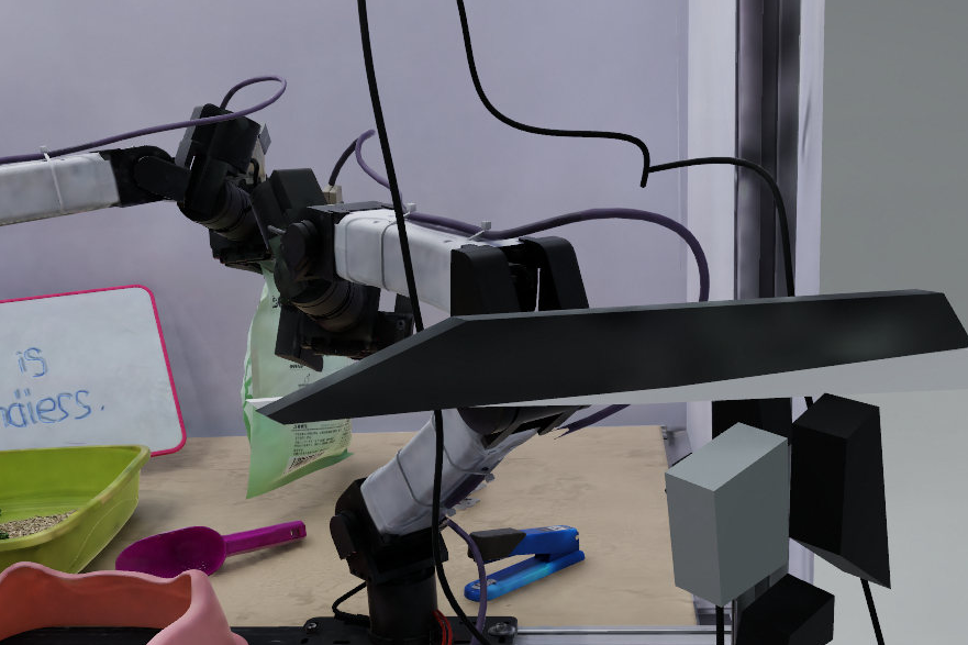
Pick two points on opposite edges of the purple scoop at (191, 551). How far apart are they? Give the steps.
True size: about 19.0 cm
Opposite edges: (117, 556), (280, 545)
Size in the image = sqrt((280 - 117)^2 + (556 - 545)^2) = 163 px
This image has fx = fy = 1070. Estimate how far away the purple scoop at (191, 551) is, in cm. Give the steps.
Depth = focal length * true size / size in the image = 1070 * 19.0 / 163 = 124.7 cm
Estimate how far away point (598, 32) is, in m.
1.547
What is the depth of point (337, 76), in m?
1.607
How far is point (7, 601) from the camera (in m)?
1.031
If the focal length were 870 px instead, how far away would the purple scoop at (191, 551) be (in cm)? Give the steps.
Depth = focal length * true size / size in the image = 870 * 19.0 / 163 = 101.4 cm
